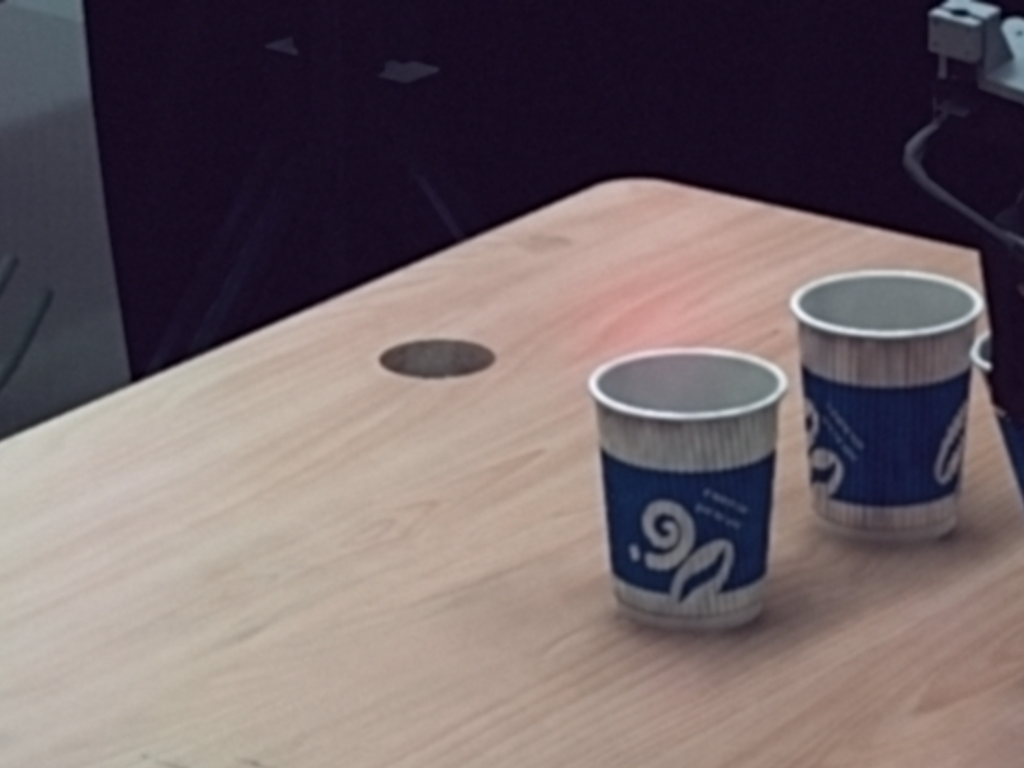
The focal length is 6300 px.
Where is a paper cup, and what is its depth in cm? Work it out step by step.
Location: (904, 398)
Edges: (886, 271), (886, 544)
Apparent span = 544 - 271 = 273 px
Real span ~ 11.2 cm
Depth = focal length * real span / apparent span = 6300 * 11.2 / 273 = 258.5 cm
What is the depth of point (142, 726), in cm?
232.2
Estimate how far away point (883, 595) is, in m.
2.436
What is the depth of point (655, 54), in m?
4.162
